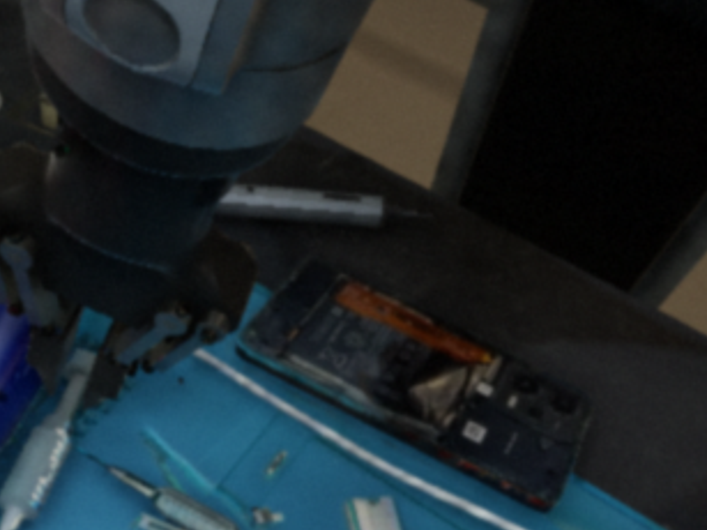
Operator: Quick check: how far is the open black phone located at (388, 353) from the spot at (72, 54)?
Robot: 26.6 cm
Operator: Check whether the distance from the camera to the spot at (268, 478) exceeds 20 cm. (Y/N)
Robot: Y
Operator: Out of the open black phone located at (388, 353) and the spot at (42, 468), which one is the farther away?
Robot: The open black phone located at (388, 353)
Operator: I want to know how far the spot at (321, 436) is from the camera.
Robot: 39.1 cm
